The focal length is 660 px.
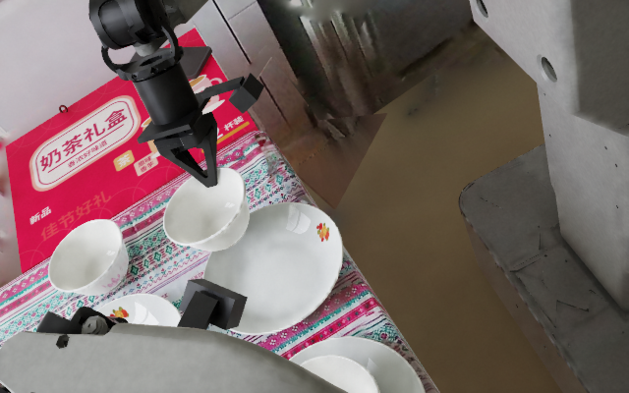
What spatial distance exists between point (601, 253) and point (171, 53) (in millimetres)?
617

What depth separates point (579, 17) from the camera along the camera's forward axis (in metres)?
0.507

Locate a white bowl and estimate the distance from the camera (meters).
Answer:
(97, 249), 0.908 meters

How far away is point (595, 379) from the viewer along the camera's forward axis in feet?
2.908

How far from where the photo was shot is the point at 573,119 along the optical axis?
2.453 feet

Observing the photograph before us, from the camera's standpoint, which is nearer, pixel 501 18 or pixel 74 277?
pixel 501 18

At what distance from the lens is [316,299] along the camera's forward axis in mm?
741

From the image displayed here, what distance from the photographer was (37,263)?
3.196 feet

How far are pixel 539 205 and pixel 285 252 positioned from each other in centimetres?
48.6

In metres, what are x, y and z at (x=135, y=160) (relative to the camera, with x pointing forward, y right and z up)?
(1.040, -0.283, 0.057)

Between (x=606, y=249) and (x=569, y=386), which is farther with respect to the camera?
(x=569, y=386)

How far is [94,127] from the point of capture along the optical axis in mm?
1127

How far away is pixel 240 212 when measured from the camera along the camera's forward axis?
29.28 inches

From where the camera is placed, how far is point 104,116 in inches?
44.73

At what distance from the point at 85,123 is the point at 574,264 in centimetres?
83.3

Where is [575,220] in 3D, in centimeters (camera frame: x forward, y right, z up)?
(92.8, 36.7, -3.4)

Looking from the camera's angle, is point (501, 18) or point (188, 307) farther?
point (501, 18)

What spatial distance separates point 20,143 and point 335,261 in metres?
0.706
